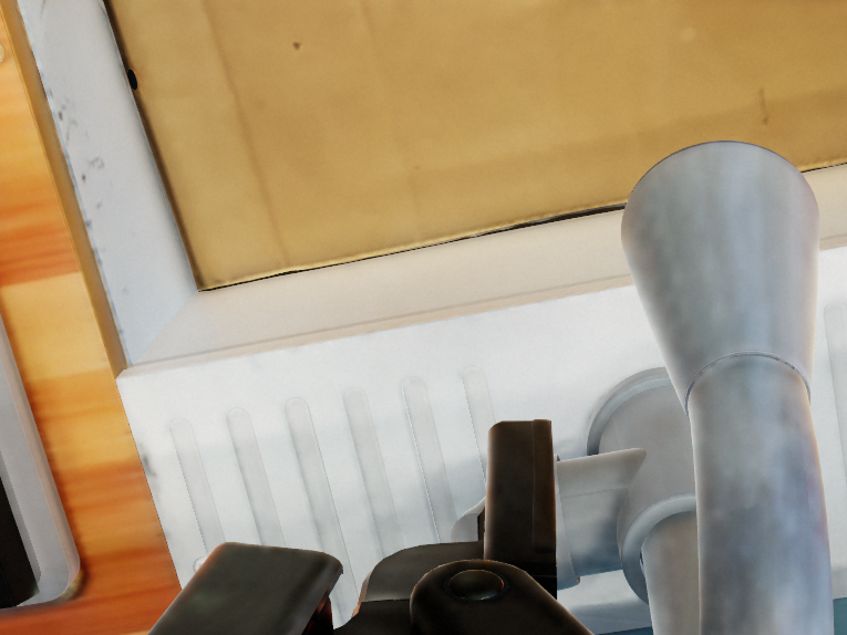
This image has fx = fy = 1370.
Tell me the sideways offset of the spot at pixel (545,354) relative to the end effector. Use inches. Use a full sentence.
Centering the tool tip on the spot at pixel (545,354) calls for a sideways translation of 1.2 inches left.

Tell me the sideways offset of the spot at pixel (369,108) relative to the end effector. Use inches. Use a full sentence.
Centering the tool tip on the spot at pixel (369,108) calls for a sideways translation of 3.6 inches left.

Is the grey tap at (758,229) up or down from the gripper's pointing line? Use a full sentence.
In the gripper's own frame, pointing straight at the grey tap at (758,229) requires the gripper to move up.

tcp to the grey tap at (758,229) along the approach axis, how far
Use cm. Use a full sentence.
Along the gripper's pointing direction, the grey tap at (758,229) lies ahead of the fingertips by 7.4 centimetres.

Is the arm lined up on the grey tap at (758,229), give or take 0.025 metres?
Yes

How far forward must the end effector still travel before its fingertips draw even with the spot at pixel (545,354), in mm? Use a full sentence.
Looking down the gripper's axis, the fingertips are behind the spot at pixel (545,354) by 226 millimetres.

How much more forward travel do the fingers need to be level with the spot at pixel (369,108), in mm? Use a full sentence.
Depth-wise, along the approach, the spot at pixel (369,108) lies in front of the fingers by 316 millimetres.

